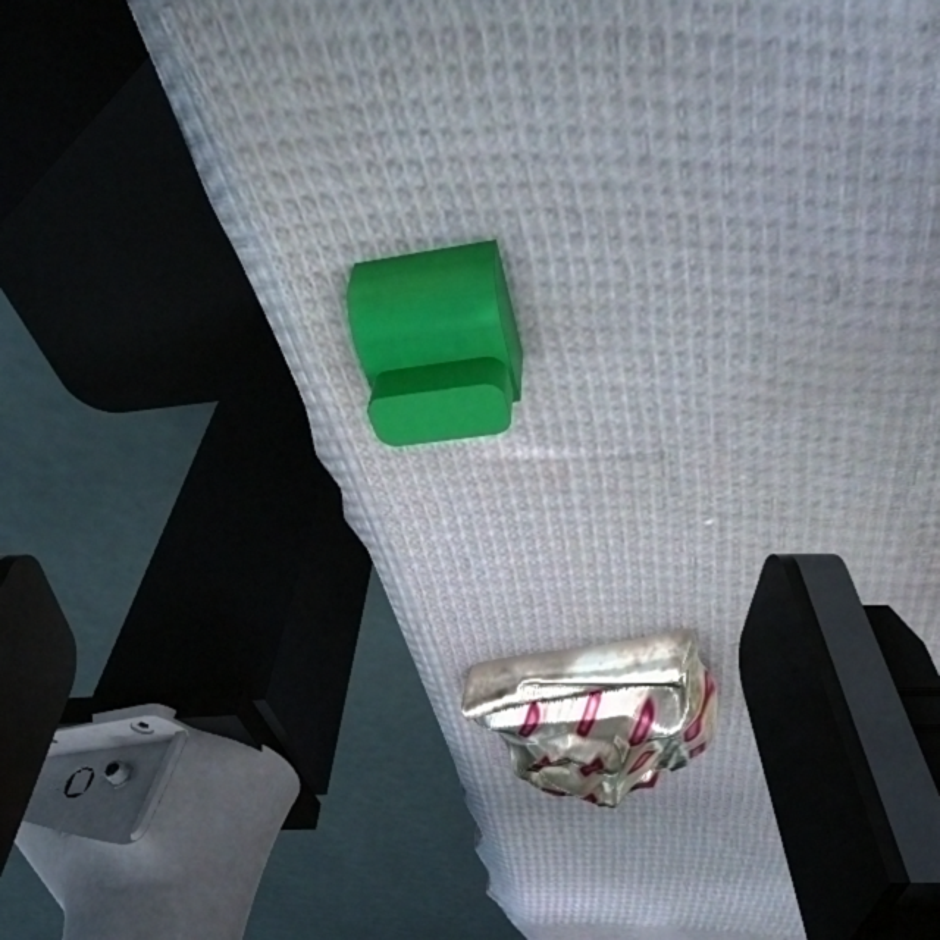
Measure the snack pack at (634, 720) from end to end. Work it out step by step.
Physical size ≈ 14.1 cm
Endpoints: (503, 741), (717, 707)
Apparent size = √((717 - 503)² + (741 - 707)²) = 217 px
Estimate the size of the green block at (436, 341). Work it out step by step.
Physical size ≈ 8.0 cm
Endpoints: (421, 251), (453, 440)
Apparent size = √((453 - 421)² + (440 - 251)²) = 192 px
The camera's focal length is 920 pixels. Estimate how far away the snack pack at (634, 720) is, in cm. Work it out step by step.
Depth = focal length × physical size / apparent size = 920 × 14.1 / 217 = 59.8 cm
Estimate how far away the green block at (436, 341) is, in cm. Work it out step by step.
Depth = focal length × physical size / apparent size = 920 × 8.0 / 192 = 38.3 cm
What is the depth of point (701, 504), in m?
0.477
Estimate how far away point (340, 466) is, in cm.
47.6
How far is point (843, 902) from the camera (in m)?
0.081
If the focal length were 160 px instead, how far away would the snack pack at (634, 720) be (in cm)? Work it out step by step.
Depth = focal length × physical size / apparent size = 160 × 14.1 / 217 = 10.4 cm
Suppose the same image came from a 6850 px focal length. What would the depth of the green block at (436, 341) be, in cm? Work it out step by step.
Depth = focal length × physical size / apparent size = 6850 × 8.0 / 192 = 285.4 cm
